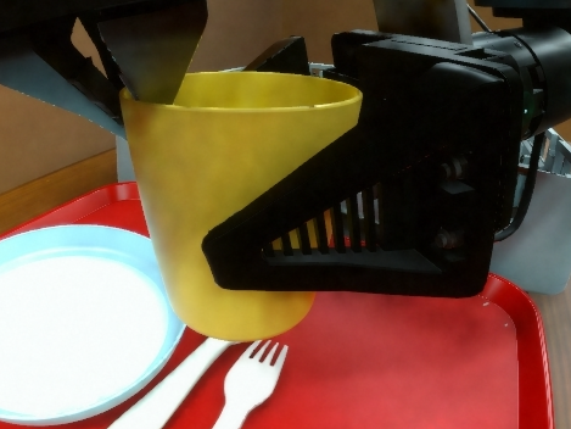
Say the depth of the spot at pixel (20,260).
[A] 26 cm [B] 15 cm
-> A
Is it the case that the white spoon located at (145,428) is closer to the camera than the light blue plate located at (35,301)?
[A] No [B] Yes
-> B
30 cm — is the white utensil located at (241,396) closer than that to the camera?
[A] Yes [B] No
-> A
